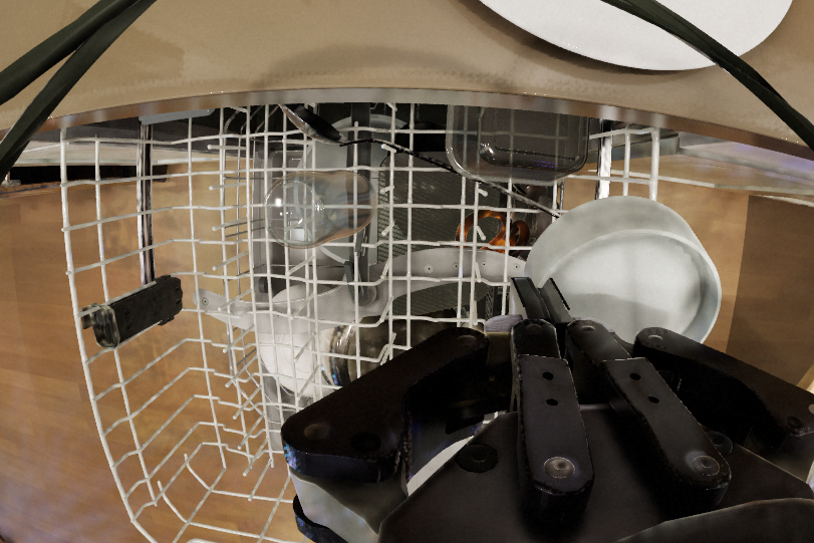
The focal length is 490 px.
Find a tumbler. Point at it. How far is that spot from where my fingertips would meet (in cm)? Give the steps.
Where the fingertips would meet: at (530, 303), depth ≈ 17.3 cm
Tumbler: at (315, 204), depth ≈ 36.6 cm
Ahead = object depth - fingertip depth = 36.6 - 17.3 = 19.3 cm
Right of the fingertips ≈ -13.6 cm
Down from the fingertips ≈ -7.9 cm
Distance = √(ahead² + right² + down²) = √(19.3² + (-13.6)² + (-7.9)²) = 24.9 cm
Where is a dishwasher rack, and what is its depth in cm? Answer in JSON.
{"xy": [116, 315], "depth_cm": 41.1}
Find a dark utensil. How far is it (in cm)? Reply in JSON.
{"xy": [312, 120], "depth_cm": 46.0}
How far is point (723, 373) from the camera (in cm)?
10.6
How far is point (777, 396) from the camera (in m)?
0.10
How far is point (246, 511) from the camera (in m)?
1.31
